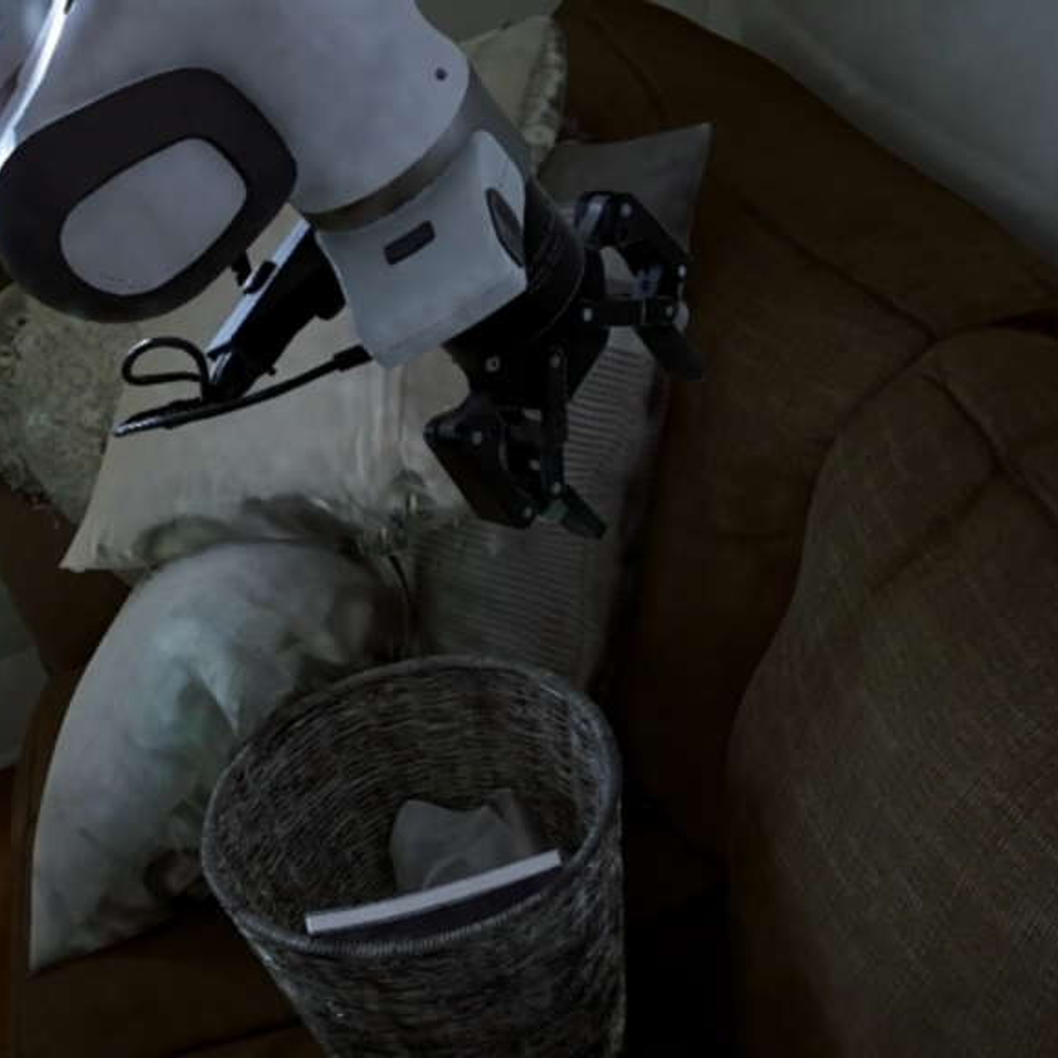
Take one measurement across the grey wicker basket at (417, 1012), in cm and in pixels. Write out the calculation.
True span ≈ 26.2 cm
Opposite edges: (202, 862), (620, 854)
Span in pixels = sqrt((620 - 202)^2 + (862 - 854)^2) = 418 px
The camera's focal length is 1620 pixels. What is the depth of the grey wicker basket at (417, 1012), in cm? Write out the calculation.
Distance from the camera = focal length * true span / span in pixels = 1620 * 26.2 / 418 = 101.5 cm
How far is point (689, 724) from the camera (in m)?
1.25
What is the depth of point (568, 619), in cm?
122.7
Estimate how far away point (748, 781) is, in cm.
103.6
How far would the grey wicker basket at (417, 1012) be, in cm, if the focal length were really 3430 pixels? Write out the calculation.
Distance from the camera = focal length * true span / span in pixels = 3430 * 26.2 / 418 = 215.0 cm
